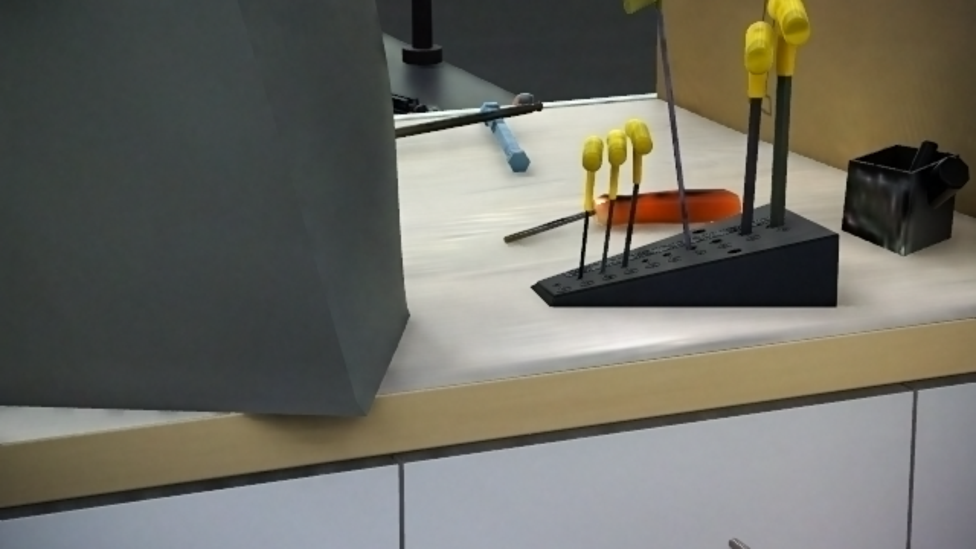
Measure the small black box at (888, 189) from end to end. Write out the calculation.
Actual span: about 8.7 cm
Endpoints: (847, 177), (953, 210)
Span in the image = sqrt((953 - 847)^2 + (210 - 177)^2) = 111 px
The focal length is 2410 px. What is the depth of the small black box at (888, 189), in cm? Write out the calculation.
Depth = focal length * actual span / span in the image = 2410 * 8.7 / 111 = 188.9 cm
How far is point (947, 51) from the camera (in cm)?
196.8
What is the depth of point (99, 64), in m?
1.46
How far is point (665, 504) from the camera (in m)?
1.62
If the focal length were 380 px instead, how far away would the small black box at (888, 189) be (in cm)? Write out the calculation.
Depth = focal length * actual span / span in the image = 380 * 8.7 / 111 = 29.8 cm
